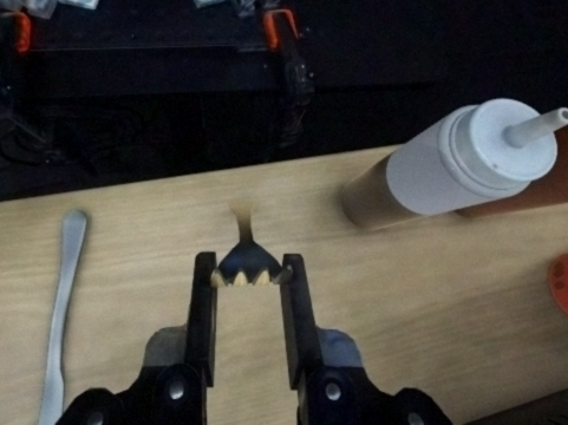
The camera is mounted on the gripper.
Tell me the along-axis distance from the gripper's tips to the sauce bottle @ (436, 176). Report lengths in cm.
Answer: 5.1cm
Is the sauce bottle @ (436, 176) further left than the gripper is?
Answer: No
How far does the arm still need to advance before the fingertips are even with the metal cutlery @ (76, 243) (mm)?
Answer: 91mm
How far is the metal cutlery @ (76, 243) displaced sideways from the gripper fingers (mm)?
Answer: Left 134mm
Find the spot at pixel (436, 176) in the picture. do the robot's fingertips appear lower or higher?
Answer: Lower
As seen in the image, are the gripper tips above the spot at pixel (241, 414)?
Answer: Yes
